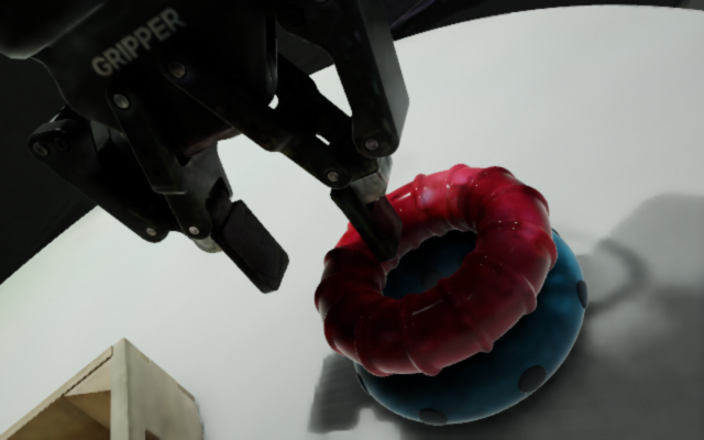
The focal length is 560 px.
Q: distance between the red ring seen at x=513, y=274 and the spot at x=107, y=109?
Approx. 0.143 meters.
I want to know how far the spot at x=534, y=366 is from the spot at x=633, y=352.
Approx. 0.036 meters.
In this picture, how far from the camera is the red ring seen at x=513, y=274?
Approx. 0.172 meters.
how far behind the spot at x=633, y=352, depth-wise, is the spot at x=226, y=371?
Approx. 0.118 meters.
